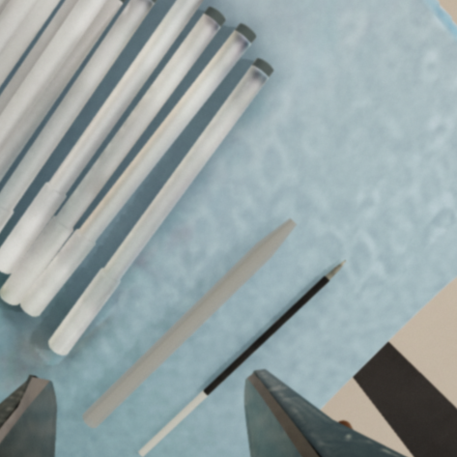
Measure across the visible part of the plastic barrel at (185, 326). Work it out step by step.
Physical size ≈ 12.7 cm
Opposite edges: (87, 424), (293, 221)
Apparent size = √((293 - 87)² + (424 - 221)²) = 289 px
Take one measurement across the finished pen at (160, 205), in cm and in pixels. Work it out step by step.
Physical size ≈ 14.8 cm
Opposite edges: (55, 351), (266, 61)
Apparent size = √((266 - 55)² + (351 - 61)²) = 359 px
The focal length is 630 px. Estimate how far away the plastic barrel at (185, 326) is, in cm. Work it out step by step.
Distance = focal length · physical size / apparent size = 630 · 12.7 / 289 = 27.7 cm
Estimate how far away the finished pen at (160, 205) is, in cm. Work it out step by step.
Distance = focal length · physical size / apparent size = 630 · 14.8 / 359 = 26.0 cm
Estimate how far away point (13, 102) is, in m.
0.242
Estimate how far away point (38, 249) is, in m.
0.263
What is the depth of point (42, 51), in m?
0.244
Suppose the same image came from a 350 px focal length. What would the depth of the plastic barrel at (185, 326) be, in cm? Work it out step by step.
Distance = focal length · physical size / apparent size = 350 · 12.7 / 289 = 15.4 cm
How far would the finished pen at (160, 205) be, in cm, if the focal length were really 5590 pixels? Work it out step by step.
Distance = focal length · physical size / apparent size = 5590 · 14.8 / 359 = 230.5 cm
